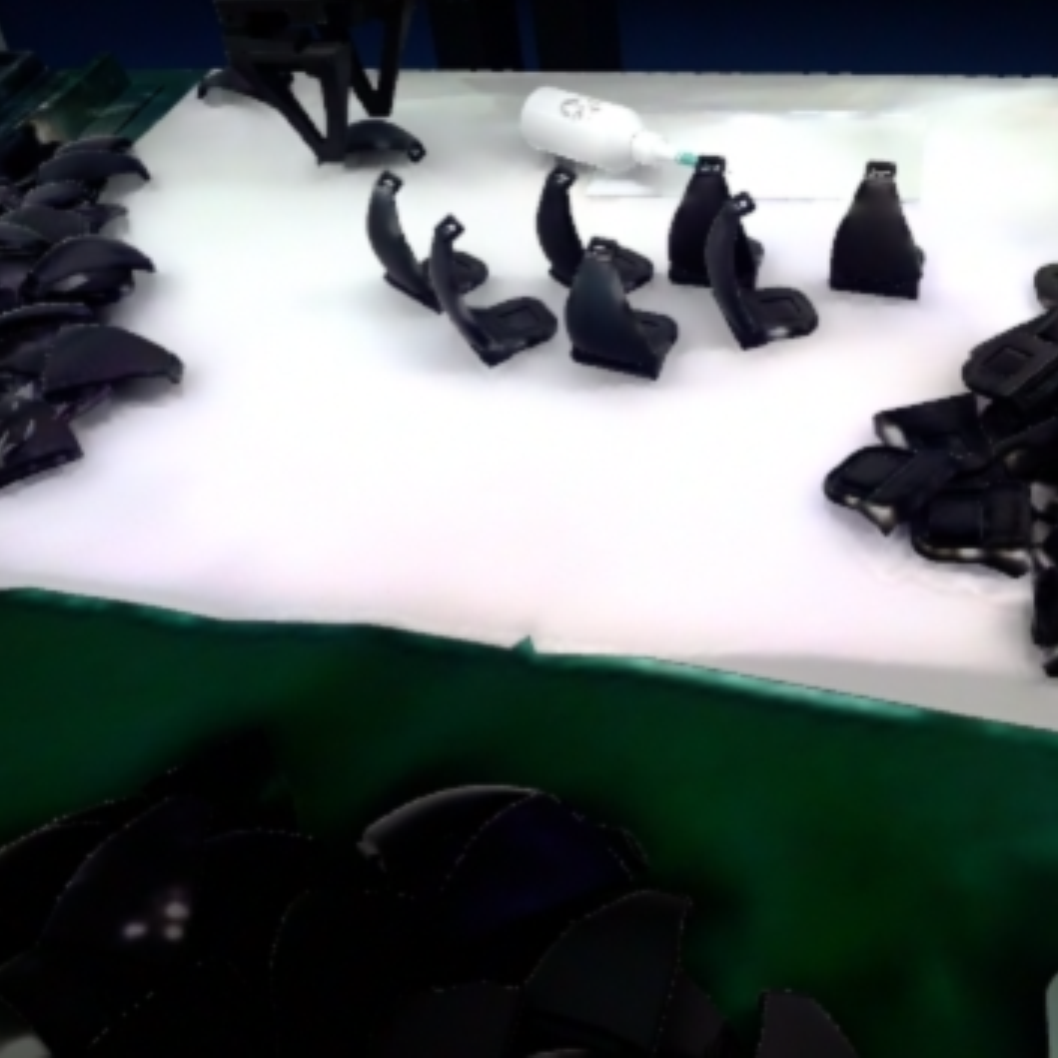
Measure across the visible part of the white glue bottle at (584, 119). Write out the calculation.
True span ≈ 3.4 cm
Edge pixels: (573, 158), (590, 98)
Span in the image = √((590 - 573)² + (158 - 98)²) = 62 px
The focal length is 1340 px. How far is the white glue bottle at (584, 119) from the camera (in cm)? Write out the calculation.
Distance = focal length × true span / span in the image = 1340 × 3.4 / 62 = 73.5 cm
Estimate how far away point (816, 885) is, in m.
0.41
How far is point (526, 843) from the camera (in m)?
0.39
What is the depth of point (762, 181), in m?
0.72
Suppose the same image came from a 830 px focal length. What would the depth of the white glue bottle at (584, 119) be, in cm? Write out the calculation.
Distance = focal length × true span / span in the image = 830 × 3.4 / 62 = 45.5 cm
